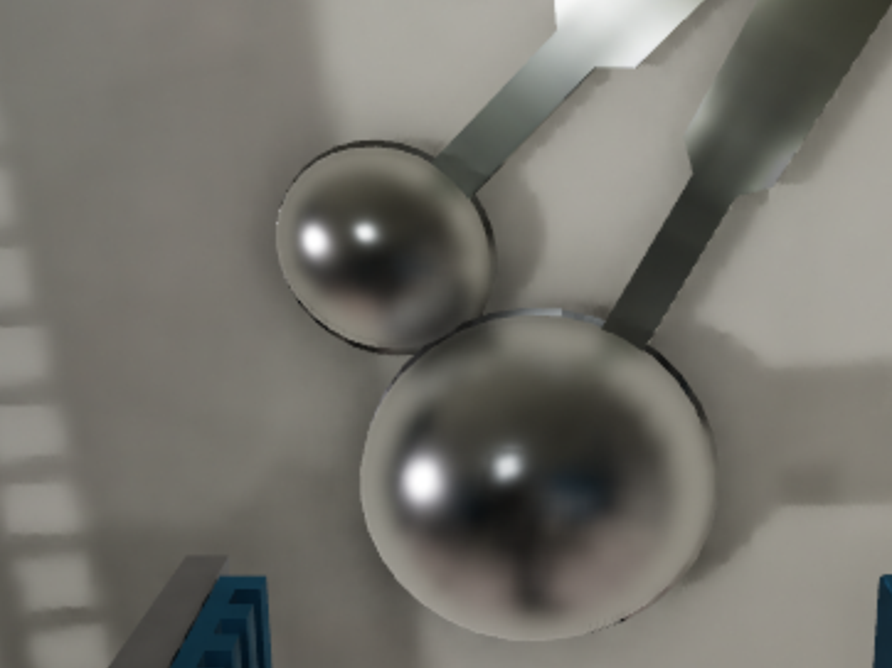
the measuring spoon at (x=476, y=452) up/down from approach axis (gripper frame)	0.4 in up
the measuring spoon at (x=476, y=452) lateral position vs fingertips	0.4 in left
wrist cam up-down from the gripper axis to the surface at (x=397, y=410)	0.4 in up
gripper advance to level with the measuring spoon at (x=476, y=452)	0.8 in
